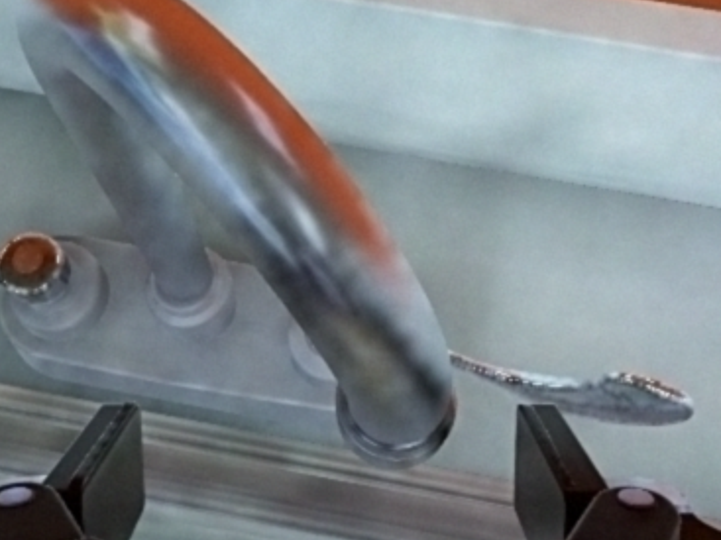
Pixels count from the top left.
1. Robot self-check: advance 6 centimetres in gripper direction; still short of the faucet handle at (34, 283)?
Yes.
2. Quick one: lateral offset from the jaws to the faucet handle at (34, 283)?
9.6 centimetres to the left.
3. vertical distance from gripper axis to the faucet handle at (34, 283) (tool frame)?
0.2 centimetres up.
